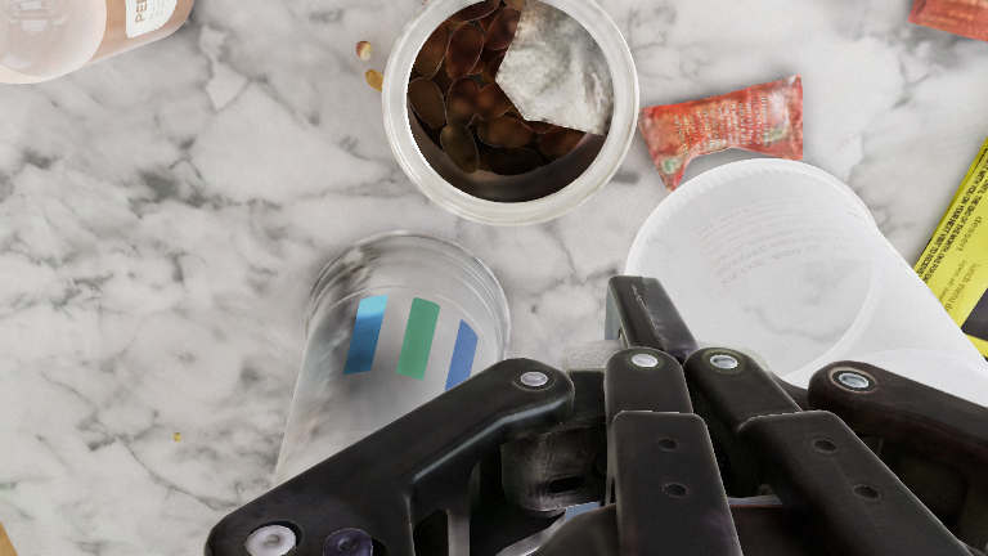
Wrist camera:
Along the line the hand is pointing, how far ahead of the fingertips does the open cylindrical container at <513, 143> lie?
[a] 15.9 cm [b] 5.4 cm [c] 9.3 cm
a
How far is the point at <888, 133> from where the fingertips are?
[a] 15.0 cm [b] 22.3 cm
b
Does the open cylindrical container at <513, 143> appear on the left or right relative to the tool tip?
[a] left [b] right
a
